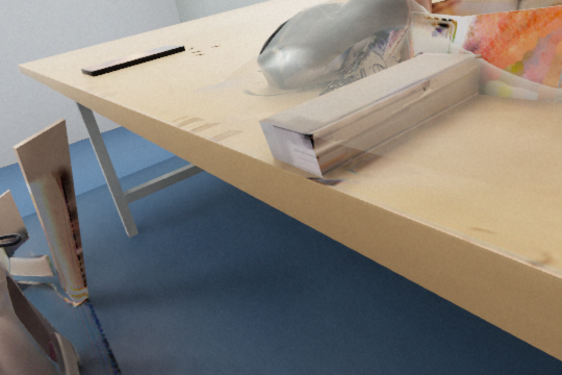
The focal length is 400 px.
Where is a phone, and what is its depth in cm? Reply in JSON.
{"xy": [125, 63], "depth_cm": 65.6}
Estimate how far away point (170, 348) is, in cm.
110.0
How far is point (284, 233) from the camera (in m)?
1.480
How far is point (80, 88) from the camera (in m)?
0.562
